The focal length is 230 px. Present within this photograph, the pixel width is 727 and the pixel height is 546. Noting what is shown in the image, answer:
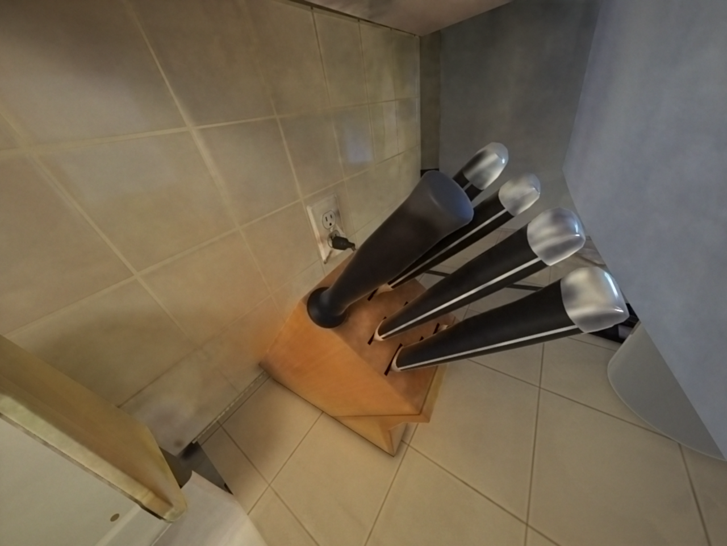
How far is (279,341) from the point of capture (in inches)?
9.39

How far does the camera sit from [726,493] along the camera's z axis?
0.200m

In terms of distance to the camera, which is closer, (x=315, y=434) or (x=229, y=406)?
(x=315, y=434)

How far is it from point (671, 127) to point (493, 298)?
1.122 feet

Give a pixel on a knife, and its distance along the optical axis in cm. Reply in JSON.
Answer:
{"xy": [555, 238], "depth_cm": 7.9}

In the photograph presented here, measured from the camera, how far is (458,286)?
0.363ft

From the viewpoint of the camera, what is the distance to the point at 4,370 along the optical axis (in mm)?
130

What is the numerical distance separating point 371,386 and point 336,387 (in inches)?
2.36

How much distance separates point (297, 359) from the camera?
24.1cm

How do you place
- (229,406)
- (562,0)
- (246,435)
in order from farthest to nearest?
(562,0) > (229,406) > (246,435)

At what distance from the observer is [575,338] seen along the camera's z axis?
34.1 centimetres

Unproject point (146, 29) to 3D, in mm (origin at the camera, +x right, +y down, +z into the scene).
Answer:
(-186, -208, 195)

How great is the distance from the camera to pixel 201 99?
9.27 inches

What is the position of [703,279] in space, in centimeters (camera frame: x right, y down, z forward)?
(15.0, 0.3, 10.1)

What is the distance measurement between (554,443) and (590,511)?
51mm

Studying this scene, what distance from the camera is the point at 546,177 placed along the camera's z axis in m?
0.539

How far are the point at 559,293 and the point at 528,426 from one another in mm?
264

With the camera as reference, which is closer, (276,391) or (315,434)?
(315,434)

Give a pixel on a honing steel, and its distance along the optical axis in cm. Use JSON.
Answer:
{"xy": [374, 269], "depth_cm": 10.5}
